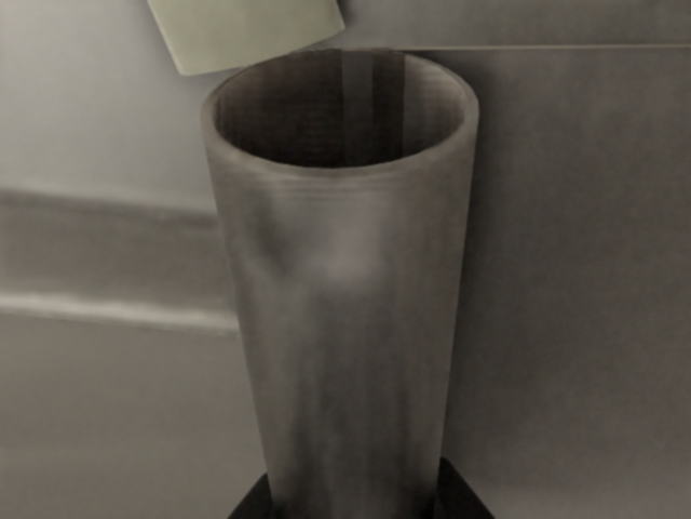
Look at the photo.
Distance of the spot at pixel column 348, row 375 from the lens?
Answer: Roughly 2.5 inches.
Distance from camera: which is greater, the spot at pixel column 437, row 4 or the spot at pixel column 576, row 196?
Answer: The spot at pixel column 437, row 4.
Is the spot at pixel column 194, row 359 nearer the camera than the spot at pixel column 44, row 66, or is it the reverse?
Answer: The spot at pixel column 44, row 66.
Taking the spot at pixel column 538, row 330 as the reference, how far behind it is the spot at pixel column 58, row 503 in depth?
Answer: Roughly 6.5 inches.
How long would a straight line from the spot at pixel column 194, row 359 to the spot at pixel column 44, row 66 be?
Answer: Roughly 3.8 inches.
